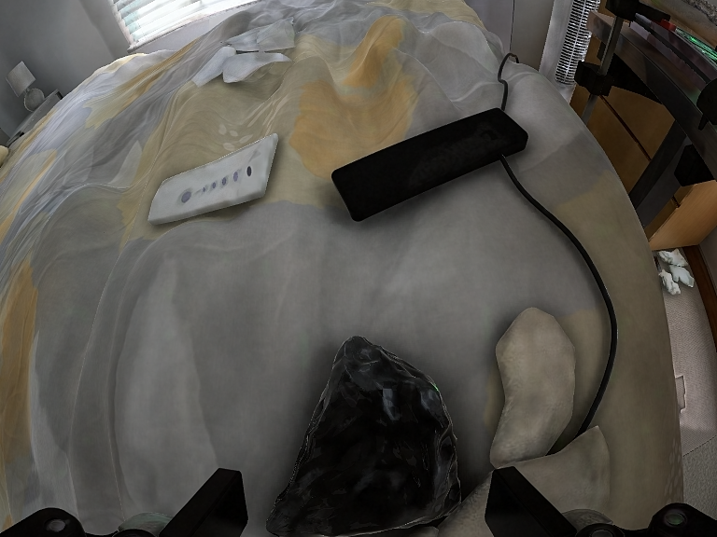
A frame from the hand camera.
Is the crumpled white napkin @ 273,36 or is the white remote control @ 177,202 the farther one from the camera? The crumpled white napkin lies farther out.
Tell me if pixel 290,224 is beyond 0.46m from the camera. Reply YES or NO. NO
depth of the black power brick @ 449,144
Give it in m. 0.223m, roughly.
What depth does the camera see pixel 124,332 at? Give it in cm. I'd say 14.1cm.
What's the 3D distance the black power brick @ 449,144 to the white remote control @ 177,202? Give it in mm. Around 226mm, point to point.
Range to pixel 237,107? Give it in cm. Depth: 35.9cm.
